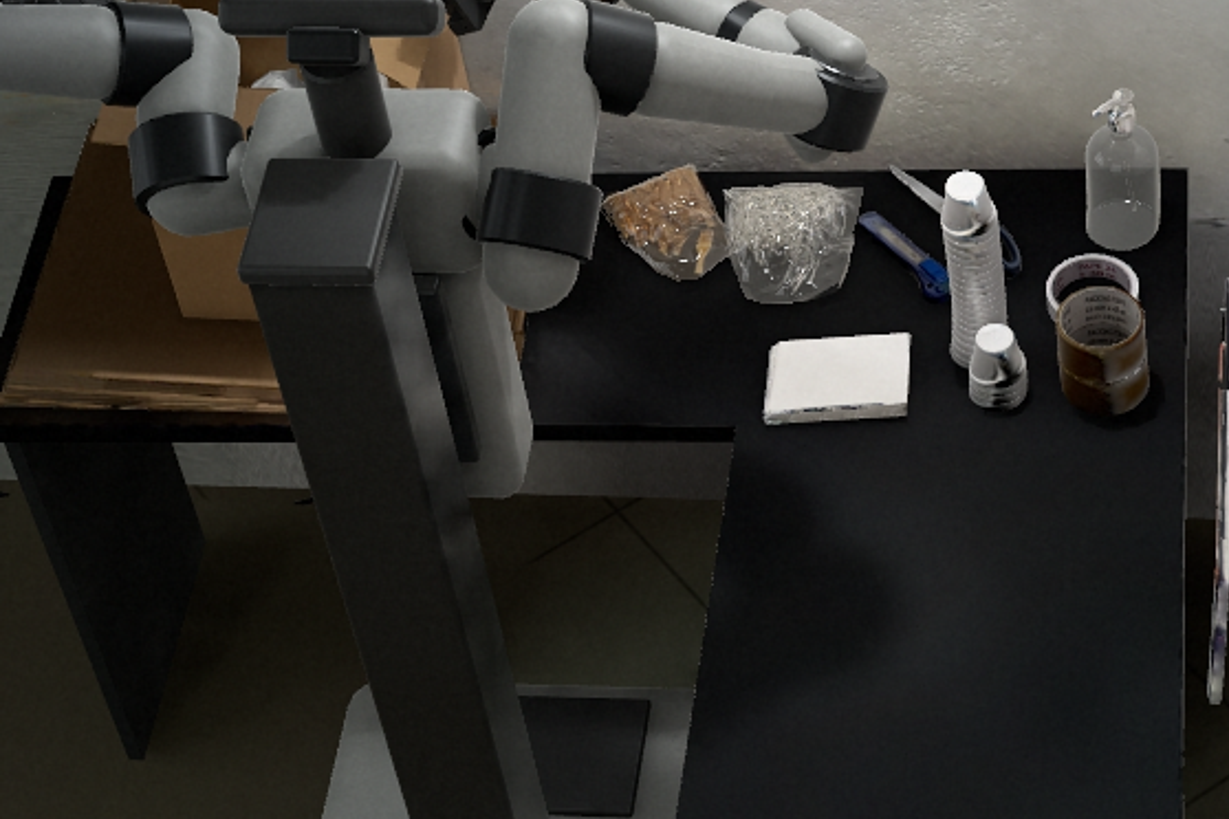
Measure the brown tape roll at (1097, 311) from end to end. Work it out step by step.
Actual size ≈ 9.7 cm
Endpoints: (1100, 286), (1100, 383)
Size in the image = 383 - 286 = 97 px
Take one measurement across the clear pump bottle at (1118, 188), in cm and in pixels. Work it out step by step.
Actual size ≈ 7.4 cm
Endpoints: (1086, 188), (1160, 188)
Size in the image = 1160 - 1086 = 74 px
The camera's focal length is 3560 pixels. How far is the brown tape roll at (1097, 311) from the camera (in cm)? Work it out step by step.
Depth = focal length × actual size / size in the image = 3560 × 9.7 / 97 = 356.0 cm
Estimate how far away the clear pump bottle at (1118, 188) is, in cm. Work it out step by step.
Depth = focal length × actual size / size in the image = 3560 × 7.4 / 74 = 356.0 cm
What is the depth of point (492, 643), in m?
3.23
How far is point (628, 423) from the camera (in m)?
3.49
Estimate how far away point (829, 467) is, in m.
3.43
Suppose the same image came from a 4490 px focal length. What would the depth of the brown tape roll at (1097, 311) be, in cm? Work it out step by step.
Depth = focal length × actual size / size in the image = 4490 × 9.7 / 97 = 449.0 cm
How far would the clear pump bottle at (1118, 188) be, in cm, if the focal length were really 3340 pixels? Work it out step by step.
Depth = focal length × actual size / size in the image = 3340 × 7.4 / 74 = 334.0 cm
